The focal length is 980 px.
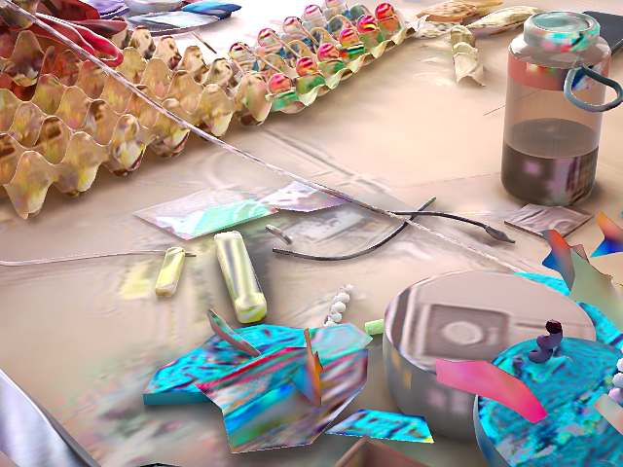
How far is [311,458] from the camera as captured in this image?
1.934 feet

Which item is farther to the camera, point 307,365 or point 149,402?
point 149,402

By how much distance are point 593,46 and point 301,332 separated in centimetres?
32.9

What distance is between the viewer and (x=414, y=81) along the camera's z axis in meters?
1.078

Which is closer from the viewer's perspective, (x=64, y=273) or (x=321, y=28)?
(x=64, y=273)

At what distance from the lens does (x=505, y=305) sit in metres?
0.647

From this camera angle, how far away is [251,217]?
83.3cm

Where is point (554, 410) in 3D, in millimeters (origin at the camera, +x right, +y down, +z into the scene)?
(136, 99, 548)

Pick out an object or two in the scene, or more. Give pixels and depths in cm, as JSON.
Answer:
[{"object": "egg tray", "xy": [324, 38], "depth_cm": 115.7}, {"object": "white twisted pipe cleaner", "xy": [345, 288], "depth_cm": 72.4}, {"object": "white cord", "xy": [427, 230], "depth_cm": 79.7}, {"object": "pale yellow block", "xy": [243, 302], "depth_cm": 70.6}, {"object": "small pinkish-grey packet", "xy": [531, 215], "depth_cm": 81.5}, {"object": "turquoise multicoloured craft", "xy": [266, 405], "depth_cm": 60.5}]

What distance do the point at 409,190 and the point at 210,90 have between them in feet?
0.778

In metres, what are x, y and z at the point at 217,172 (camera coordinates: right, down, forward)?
(-0.088, -0.057, 0.911)

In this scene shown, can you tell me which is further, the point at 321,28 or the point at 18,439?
the point at 321,28

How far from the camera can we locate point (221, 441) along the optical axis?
606 mm

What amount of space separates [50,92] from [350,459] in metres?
0.703

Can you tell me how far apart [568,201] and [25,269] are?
0.450 metres

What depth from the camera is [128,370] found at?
668mm

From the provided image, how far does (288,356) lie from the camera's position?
2.063 ft

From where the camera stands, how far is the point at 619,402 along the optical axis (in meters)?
0.541
